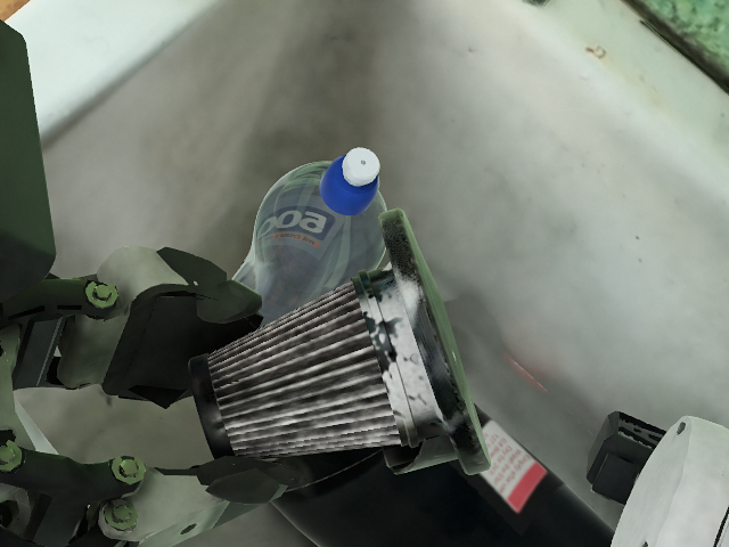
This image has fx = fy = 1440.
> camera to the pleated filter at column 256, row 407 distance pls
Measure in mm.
396mm
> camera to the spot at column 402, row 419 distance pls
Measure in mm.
396mm
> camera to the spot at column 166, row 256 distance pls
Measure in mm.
403mm
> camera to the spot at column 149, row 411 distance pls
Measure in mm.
793mm
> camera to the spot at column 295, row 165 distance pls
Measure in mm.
791mm
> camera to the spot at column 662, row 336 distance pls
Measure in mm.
696mm
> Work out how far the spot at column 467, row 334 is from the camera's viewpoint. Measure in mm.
797mm
